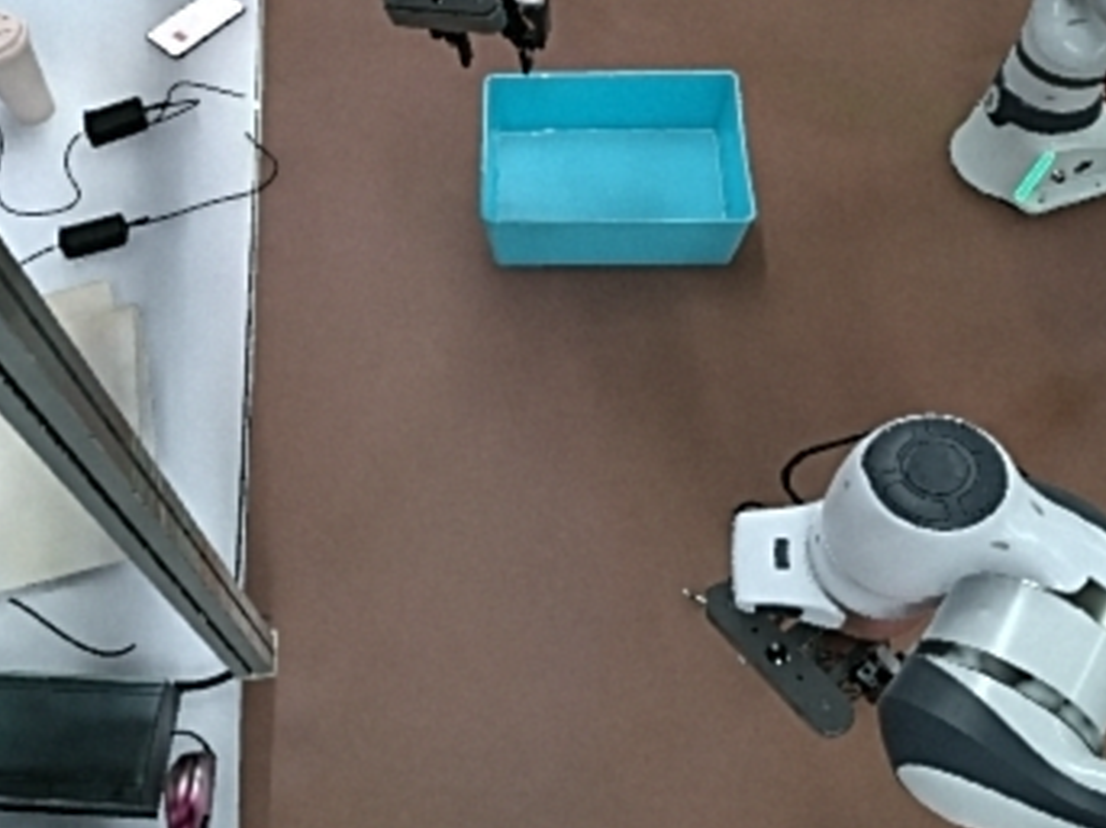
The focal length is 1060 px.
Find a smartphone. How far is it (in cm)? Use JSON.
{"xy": [175, 40], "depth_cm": 157.1}
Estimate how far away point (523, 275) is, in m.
1.334
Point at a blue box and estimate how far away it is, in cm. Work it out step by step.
Location: (572, 159)
Opposite edges: (483, 167), (747, 167)
Size in the image = 747 - 483 = 264 px
Physical size ≈ 32.8 cm
Distance from the camera = focal length × physical size / size in the image = 1060 × 32.8 / 264 = 131.7 cm
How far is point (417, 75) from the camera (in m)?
1.522
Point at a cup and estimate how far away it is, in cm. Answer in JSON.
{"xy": [27, 104], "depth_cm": 146.5}
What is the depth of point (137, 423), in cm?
123.5
